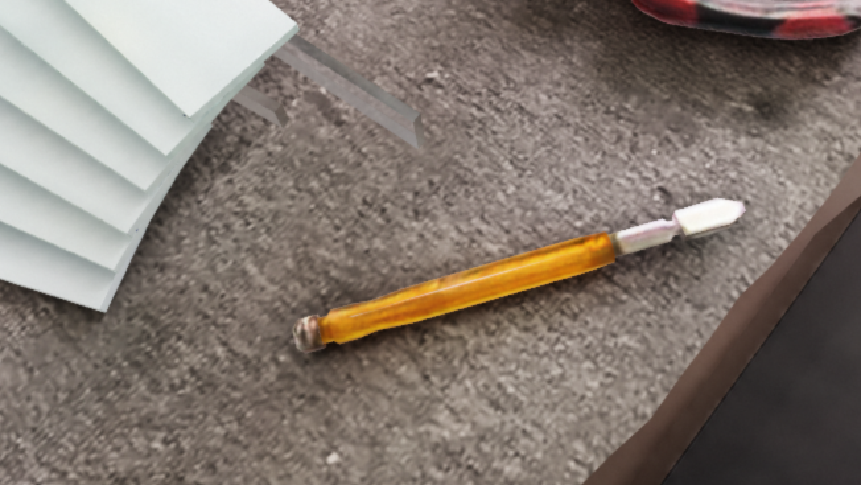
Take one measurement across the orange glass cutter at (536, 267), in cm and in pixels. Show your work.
True span ≈ 17.4 cm
Edges: (319, 331), (743, 207)
Span in pixels = sqrt((743 - 319)^2 + (331 - 207)^2) = 442 px
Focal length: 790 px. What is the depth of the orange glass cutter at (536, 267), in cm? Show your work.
Distance from the camera = focal length * true span / span in pixels = 790 * 17.4 / 442 = 31.1 cm
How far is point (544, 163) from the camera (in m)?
0.340
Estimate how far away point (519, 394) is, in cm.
30.0
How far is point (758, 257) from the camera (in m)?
0.319
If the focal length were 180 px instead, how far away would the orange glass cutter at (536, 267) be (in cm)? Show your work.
Distance from the camera = focal length * true span / span in pixels = 180 * 17.4 / 442 = 7.1 cm
